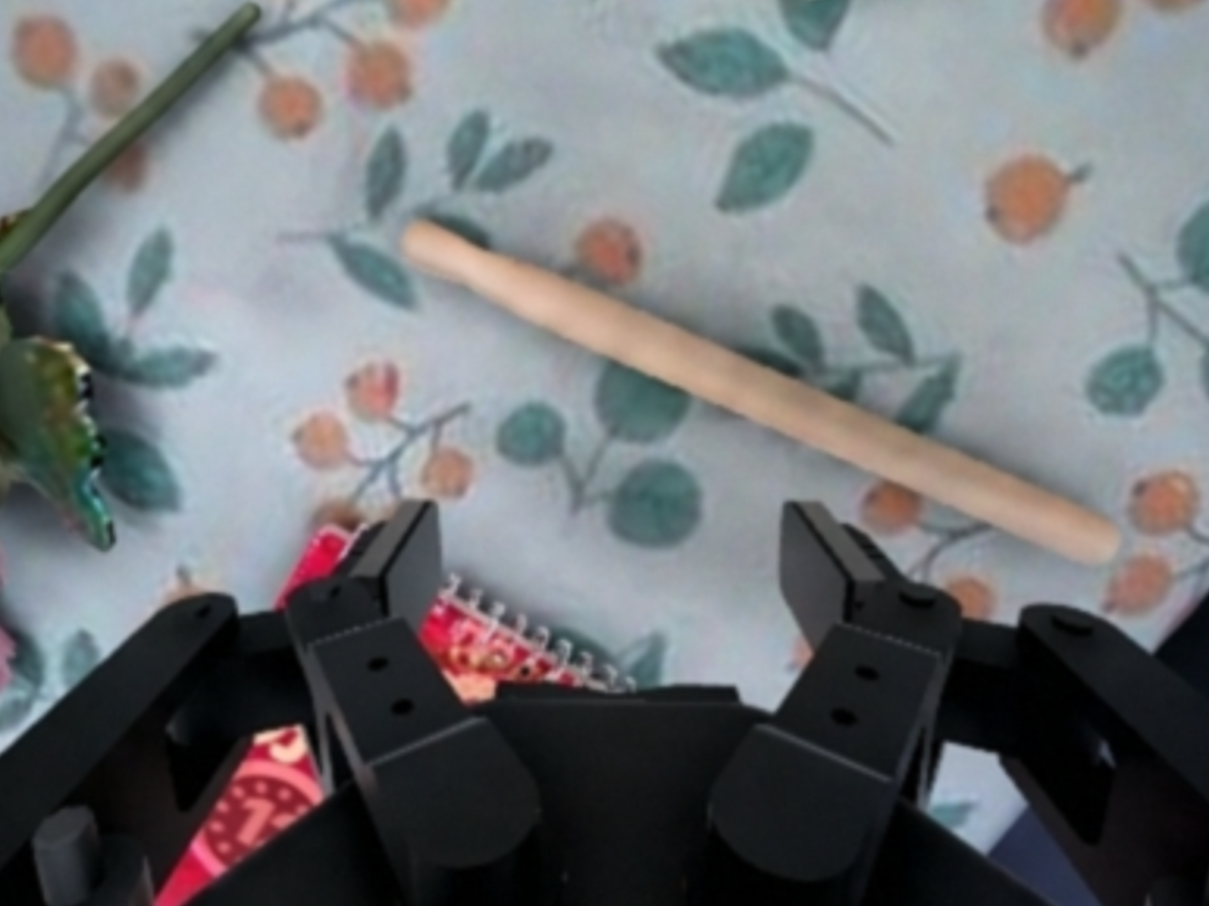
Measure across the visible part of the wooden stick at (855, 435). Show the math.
Actual size ≈ 23.1 cm
Edges: (404, 235), (1115, 551)
Apparent size = sqrt((1115 - 404)^2 + (551 - 235)^2) = 778 px
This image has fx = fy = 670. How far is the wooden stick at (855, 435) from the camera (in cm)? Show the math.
Depth = focal length * actual size / apparent size = 670 * 23.1 / 778 = 19.9 cm
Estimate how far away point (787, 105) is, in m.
0.202
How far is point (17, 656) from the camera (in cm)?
24.0
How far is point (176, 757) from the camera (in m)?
0.100
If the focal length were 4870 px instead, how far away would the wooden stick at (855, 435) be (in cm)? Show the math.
Depth = focal length * actual size / apparent size = 4870 * 23.1 / 778 = 144.6 cm
